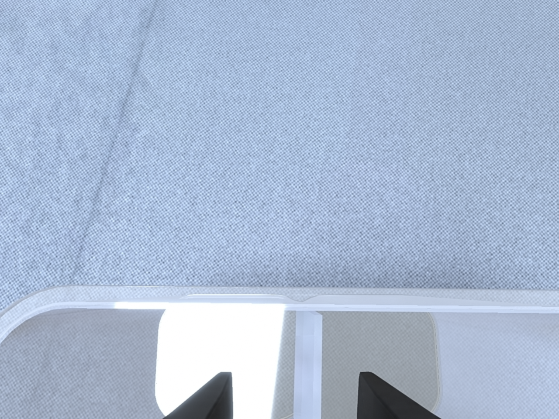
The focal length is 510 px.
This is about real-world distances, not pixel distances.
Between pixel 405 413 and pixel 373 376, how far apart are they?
25mm

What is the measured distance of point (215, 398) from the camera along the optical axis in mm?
92

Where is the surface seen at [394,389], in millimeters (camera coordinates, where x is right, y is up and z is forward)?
(22, -35, 98)

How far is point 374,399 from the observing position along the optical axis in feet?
0.32

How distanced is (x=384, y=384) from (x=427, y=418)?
0.069ft

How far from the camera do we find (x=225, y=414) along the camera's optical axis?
100 millimetres

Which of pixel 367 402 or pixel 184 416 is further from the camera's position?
pixel 367 402

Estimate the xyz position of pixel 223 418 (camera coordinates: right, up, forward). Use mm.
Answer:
(-11, -40, 97)

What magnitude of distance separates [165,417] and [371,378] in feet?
0.15

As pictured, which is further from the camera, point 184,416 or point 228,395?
point 228,395

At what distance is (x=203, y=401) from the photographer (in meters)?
0.09

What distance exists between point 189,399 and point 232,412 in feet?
0.09

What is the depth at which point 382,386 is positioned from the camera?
0.328 feet

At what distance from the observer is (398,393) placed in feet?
0.31

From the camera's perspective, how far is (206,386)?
0.10 metres

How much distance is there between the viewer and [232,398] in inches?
4.49

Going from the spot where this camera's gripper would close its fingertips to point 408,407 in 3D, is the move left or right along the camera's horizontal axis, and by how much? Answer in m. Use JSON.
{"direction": "right", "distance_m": 0.019}

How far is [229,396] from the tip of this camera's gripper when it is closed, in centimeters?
1.7

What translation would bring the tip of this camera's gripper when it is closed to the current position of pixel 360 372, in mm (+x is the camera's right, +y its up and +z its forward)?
(14, 7, -4)

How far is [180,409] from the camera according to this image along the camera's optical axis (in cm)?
8.5

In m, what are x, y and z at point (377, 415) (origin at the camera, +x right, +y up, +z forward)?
(0.018, -0.038, 0.094)
